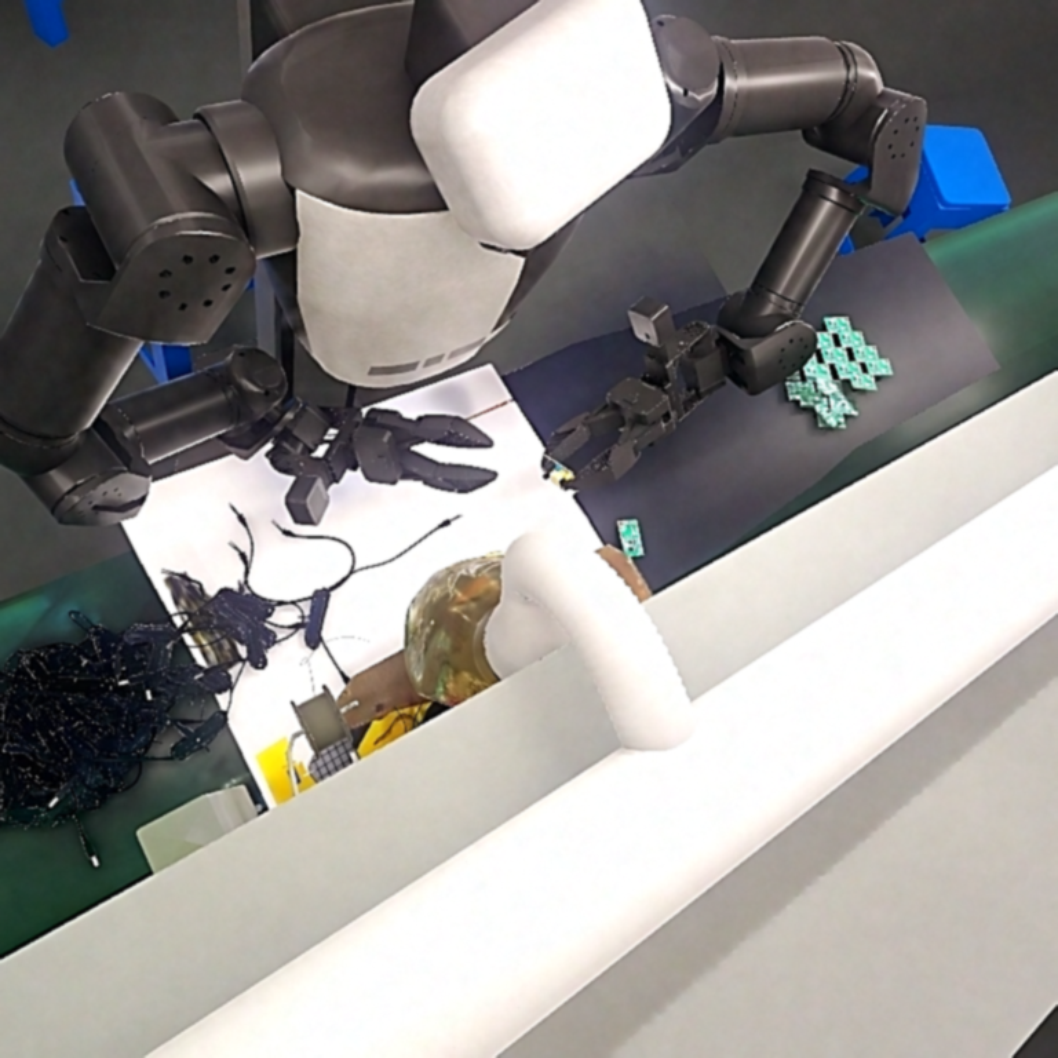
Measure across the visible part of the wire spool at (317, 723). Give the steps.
Actual size: about 3.1 cm
Edges: (304, 730), (341, 712)
Apparent size = sqrt((341 - 304)^2 + (730 - 712)^2) = 41 px
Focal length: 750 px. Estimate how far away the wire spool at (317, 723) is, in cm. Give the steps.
Distance = focal length * actual size / apparent size = 750 * 3.1 / 41 = 56.7 cm
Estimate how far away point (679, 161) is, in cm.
77.8
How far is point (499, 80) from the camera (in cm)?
41.8
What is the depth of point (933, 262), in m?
1.606
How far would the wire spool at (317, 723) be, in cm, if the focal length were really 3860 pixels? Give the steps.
Distance = focal length * actual size / apparent size = 3860 * 3.1 / 41 = 291.9 cm
